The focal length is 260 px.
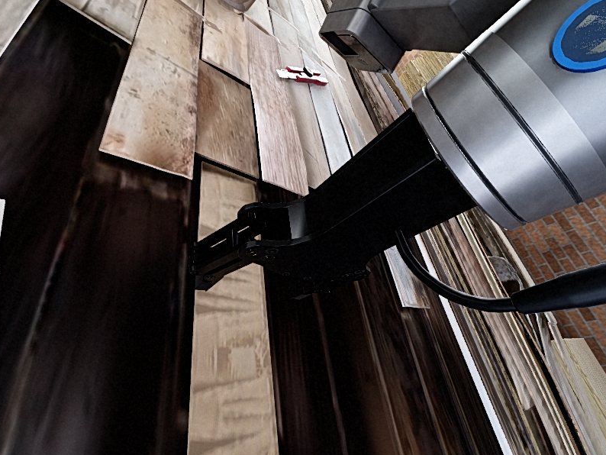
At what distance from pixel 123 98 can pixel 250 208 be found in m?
0.20

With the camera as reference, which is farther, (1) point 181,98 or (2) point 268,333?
(1) point 181,98

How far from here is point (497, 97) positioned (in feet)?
0.23

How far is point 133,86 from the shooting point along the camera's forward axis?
0.24m

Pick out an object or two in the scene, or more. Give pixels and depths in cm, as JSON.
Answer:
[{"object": "wood strip", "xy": [266, 57], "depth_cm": 48.0}, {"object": "red utility knife", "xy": [292, 74], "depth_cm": 50.3}]

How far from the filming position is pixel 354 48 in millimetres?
164

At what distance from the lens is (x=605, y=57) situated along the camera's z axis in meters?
0.06

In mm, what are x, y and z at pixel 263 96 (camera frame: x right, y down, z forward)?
(-66, -188, 386)

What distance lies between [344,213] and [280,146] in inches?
10.17

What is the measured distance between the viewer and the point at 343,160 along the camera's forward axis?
1.586ft

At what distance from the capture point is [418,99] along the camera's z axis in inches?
3.48

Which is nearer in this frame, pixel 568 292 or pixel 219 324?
pixel 568 292

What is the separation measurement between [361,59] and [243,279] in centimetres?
18.1

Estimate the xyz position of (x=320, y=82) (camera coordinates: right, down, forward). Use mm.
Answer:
(25, -300, 575)

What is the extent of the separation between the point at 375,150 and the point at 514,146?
0.04m

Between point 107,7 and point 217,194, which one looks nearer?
point 217,194

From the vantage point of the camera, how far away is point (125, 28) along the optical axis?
0.899ft

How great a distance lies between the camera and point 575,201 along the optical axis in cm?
7.8
